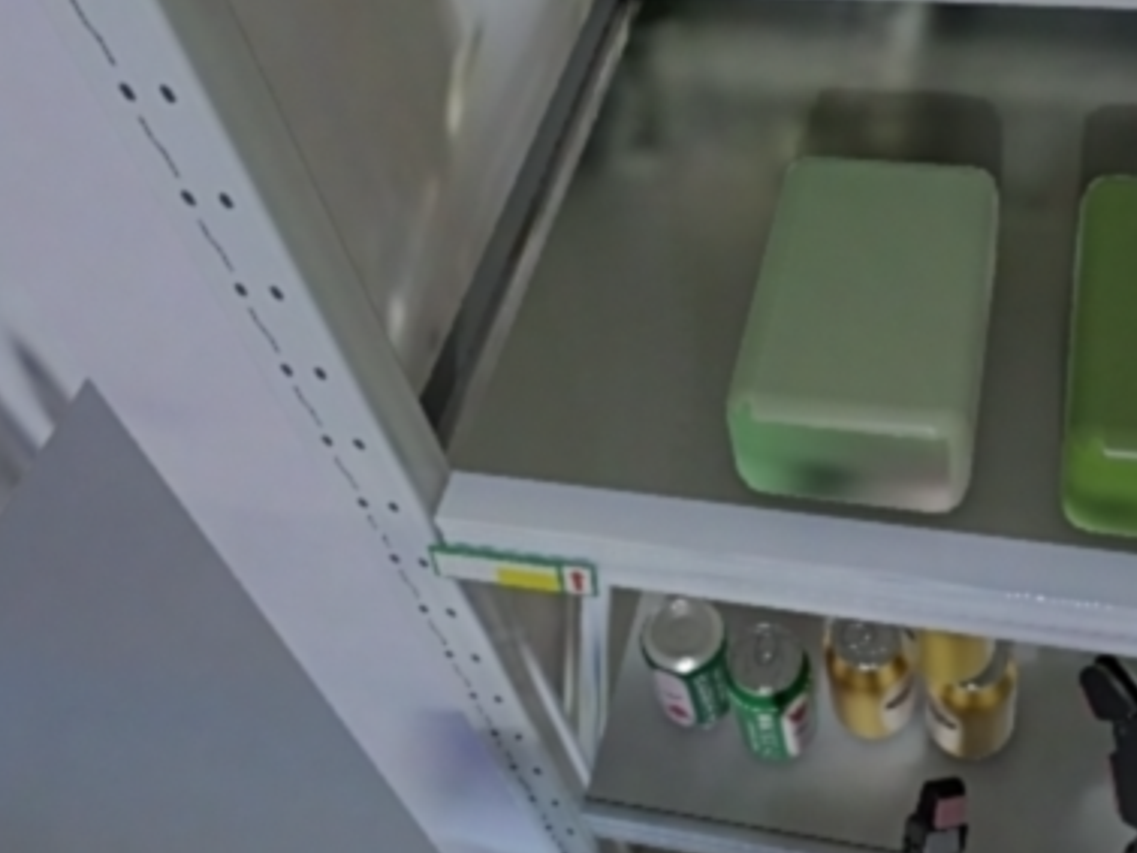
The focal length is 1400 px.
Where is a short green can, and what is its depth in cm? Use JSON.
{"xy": [767, 664], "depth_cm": 102.1}
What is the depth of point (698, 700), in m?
1.061
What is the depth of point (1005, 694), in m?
1.004
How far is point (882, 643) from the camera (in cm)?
102.4
